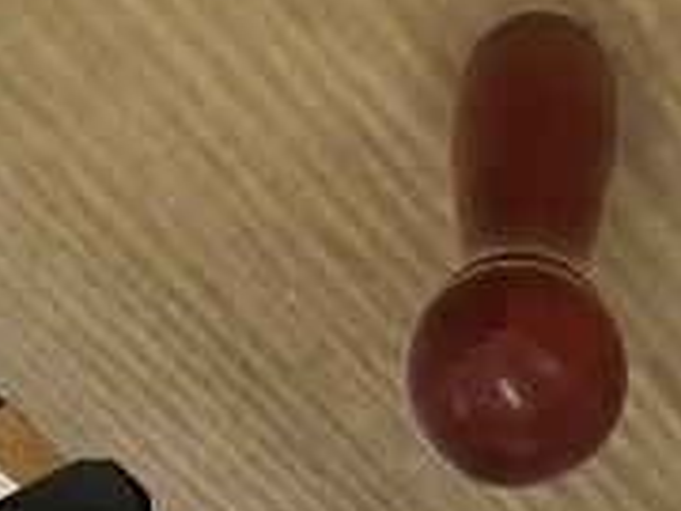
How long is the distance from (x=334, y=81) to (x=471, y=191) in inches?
1.73

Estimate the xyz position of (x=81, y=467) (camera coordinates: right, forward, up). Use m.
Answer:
(-0.018, 0.113, -0.015)

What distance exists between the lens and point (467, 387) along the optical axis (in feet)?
0.375

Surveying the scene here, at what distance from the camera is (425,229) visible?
18.9 centimetres

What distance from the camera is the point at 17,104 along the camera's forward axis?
0.189m

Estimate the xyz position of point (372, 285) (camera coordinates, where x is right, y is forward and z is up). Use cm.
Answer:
(0.4, 19.4, -0.4)

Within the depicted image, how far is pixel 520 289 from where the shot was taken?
11.6cm

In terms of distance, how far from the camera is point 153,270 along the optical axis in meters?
0.197

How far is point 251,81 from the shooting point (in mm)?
183

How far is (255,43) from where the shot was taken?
0.180m

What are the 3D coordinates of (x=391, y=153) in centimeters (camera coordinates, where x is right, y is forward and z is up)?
(0.6, 18.5, 1.2)

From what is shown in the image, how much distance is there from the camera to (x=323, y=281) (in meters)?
0.195

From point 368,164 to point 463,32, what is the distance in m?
0.021

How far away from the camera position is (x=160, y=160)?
7.46 inches

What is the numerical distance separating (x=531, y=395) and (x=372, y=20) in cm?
7.5
